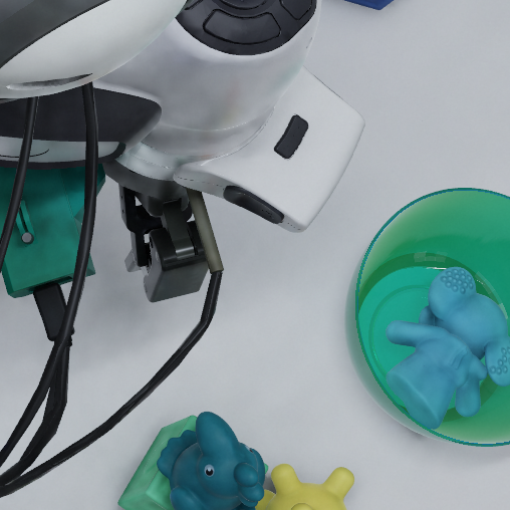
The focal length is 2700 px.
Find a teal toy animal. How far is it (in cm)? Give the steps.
Location: (195, 468)
Endpoints: (157, 460), (262, 460)
Apparent span = 262 − 157 = 105 px
Actual span ≈ 5.9 cm
Depth = focal length × actual span ÷ apparent span = 2700 × 5.9 ÷ 105 = 151.7 cm
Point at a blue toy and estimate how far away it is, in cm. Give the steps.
Location: (467, 318)
Endpoints: (398, 397), (498, 307)
Apparent span = √((498 − 398)² + (397 − 307)²) = 135 px
Actual span ≈ 8.2 cm
Depth = focal length × actual span ÷ apparent span = 2700 × 8.2 ÷ 135 = 164.0 cm
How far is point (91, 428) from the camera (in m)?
1.55
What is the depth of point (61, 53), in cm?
73.4
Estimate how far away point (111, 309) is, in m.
1.57
